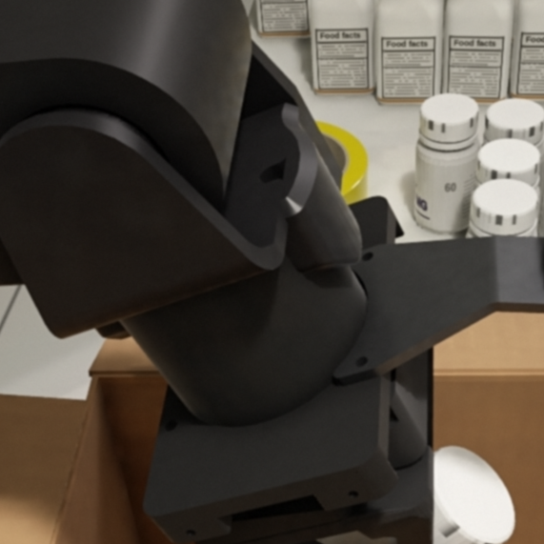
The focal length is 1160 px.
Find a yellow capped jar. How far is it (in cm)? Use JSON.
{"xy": [421, 58], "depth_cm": 81.0}
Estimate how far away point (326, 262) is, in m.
0.270
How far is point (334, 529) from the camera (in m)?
0.301
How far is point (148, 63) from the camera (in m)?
0.226
